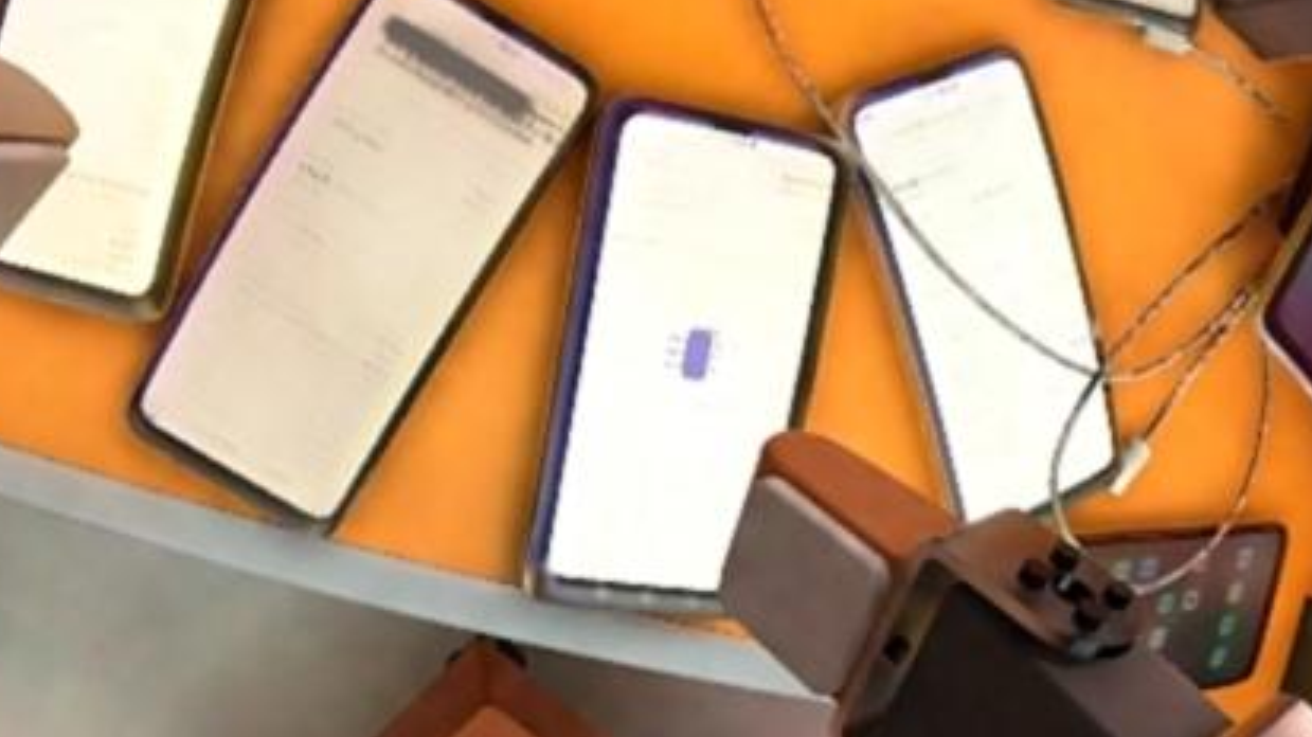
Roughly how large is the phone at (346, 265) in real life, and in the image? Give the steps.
Real size ~ 17.3 cm
Opposite edges: (213, 483), (501, 13)
Size in pixels = sqrt((501 - 213)**2 + (483 - 13)**2) = 551 px
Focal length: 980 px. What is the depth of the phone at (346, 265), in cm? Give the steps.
Depth = focal length * real size / size in pixels = 980 * 17.3 / 551 = 30.8 cm
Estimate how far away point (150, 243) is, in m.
0.280
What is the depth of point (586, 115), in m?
0.291
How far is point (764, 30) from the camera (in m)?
0.302
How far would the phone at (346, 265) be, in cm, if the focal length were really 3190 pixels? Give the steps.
Depth = focal length * real size / size in pixels = 3190 * 17.3 / 551 = 100.2 cm
